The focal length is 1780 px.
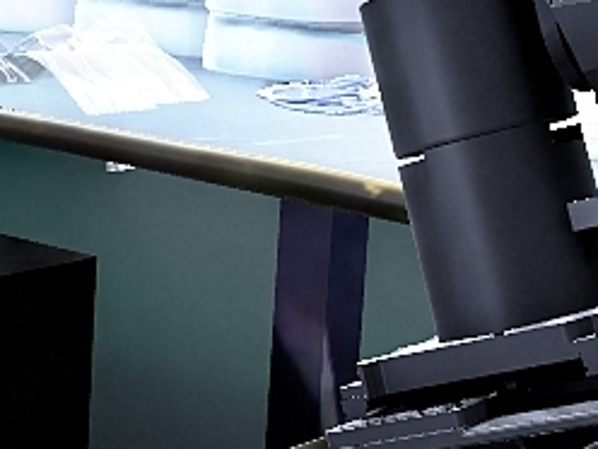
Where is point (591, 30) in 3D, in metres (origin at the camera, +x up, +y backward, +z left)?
(0.053, -0.481, -0.080)

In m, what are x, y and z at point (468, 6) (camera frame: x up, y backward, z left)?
(0.062, -0.505, -0.048)

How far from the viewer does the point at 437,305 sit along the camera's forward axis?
522 mm

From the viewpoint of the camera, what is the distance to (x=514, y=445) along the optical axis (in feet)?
1.656

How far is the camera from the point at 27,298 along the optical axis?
157.5 cm

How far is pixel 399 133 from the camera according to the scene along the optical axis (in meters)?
0.522

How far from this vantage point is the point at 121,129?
84.1cm

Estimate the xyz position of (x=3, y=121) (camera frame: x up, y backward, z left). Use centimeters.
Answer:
(4.9, -87.0, 14.1)

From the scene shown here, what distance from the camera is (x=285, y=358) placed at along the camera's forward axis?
844 millimetres

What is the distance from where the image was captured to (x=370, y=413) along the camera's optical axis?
519 mm

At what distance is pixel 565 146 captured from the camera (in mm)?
512

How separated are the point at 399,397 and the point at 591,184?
8.5cm

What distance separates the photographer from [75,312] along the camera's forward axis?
1.627 meters
